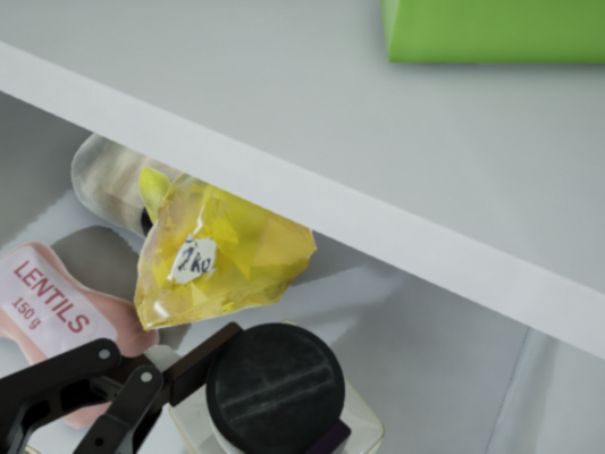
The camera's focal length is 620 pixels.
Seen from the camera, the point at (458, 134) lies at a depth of 118 millimetres.
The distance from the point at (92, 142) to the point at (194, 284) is 170 millimetres.
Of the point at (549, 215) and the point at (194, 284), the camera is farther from the point at (194, 284).
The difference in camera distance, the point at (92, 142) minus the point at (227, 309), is 94 millimetres.
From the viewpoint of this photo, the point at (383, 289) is 455 millimetres away.
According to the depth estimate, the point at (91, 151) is 460 millimetres from the camera.
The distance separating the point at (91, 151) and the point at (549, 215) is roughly 409 millimetres.
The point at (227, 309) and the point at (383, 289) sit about 132 millimetres from each other.
